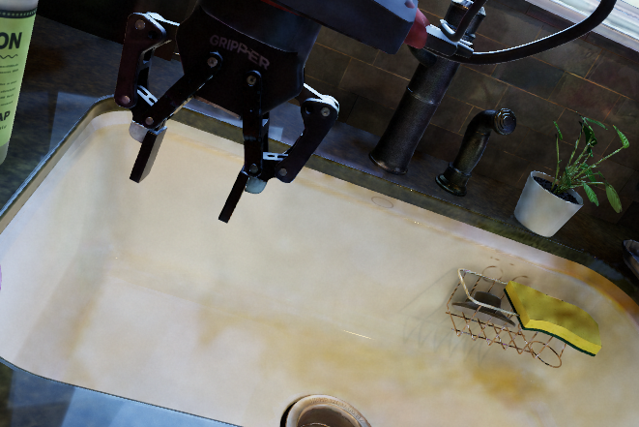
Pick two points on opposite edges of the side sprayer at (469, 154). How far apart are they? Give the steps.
Actual span ≈ 13.6 cm
Opposite edges: (444, 189), (505, 108)
Span in pixels = √((505 - 444)² + (189 - 108)²) = 101 px
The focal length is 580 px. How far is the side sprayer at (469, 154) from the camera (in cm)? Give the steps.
Depth = focal length × actual span / span in pixels = 580 × 13.6 / 101 = 78.1 cm
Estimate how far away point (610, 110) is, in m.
0.868
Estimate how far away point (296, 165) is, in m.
0.369
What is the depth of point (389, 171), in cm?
76.4
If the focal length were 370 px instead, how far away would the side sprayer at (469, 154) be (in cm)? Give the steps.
Depth = focal length × actual span / span in pixels = 370 × 13.6 / 101 = 49.8 cm
